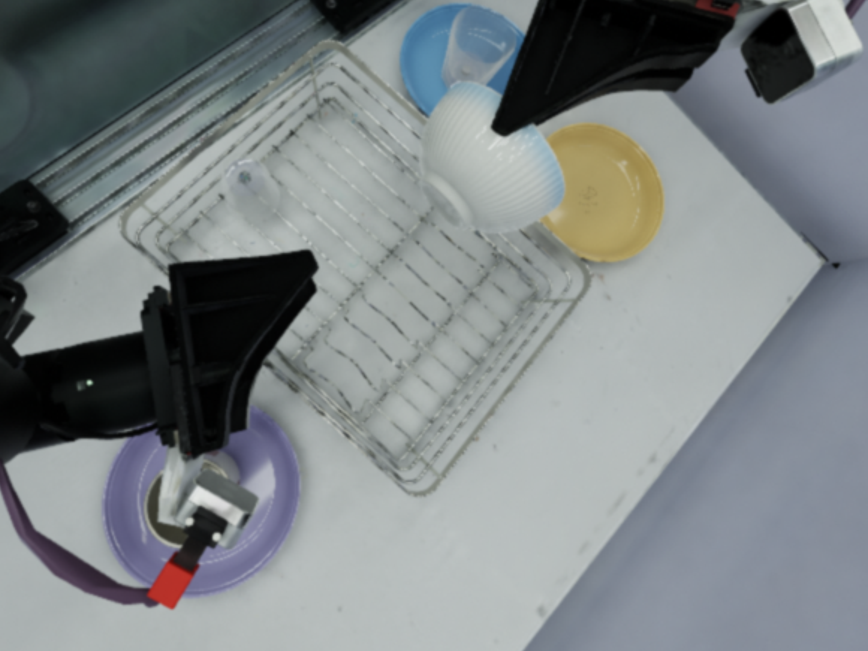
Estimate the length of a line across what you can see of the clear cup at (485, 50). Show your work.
Actual size: about 7.9 cm
Edges: (449, 43), (510, 56)
Apparent size = sqrt((510 - 449)^2 + (56 - 43)^2) = 62 px
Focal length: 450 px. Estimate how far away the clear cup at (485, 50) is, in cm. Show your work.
Distance from the camera = focal length * actual size / apparent size = 450 * 7.9 / 62 = 57.3 cm
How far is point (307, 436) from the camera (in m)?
0.521
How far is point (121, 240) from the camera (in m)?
0.528
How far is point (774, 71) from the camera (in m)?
0.251
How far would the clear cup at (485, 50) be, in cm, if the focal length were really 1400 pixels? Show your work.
Distance from the camera = focal length * actual size / apparent size = 1400 * 7.9 / 62 = 178.4 cm
